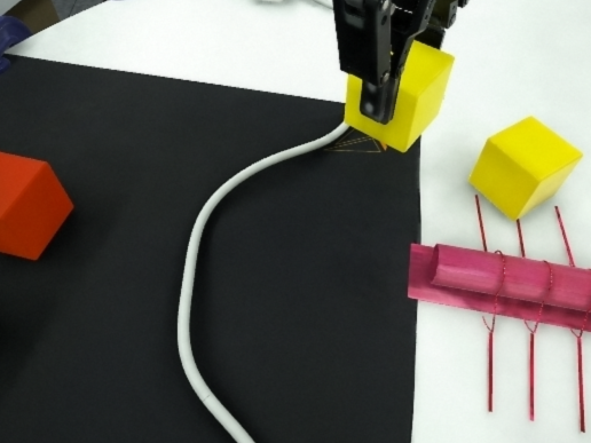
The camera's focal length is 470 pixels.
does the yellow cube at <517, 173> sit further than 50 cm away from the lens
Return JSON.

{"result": false}

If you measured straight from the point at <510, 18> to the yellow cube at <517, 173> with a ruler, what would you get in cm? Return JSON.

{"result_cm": 29.3}

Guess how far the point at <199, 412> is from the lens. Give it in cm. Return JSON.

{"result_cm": 27.3}

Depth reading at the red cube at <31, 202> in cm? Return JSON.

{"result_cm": 30.9}

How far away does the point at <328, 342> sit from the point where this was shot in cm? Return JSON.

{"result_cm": 29.7}

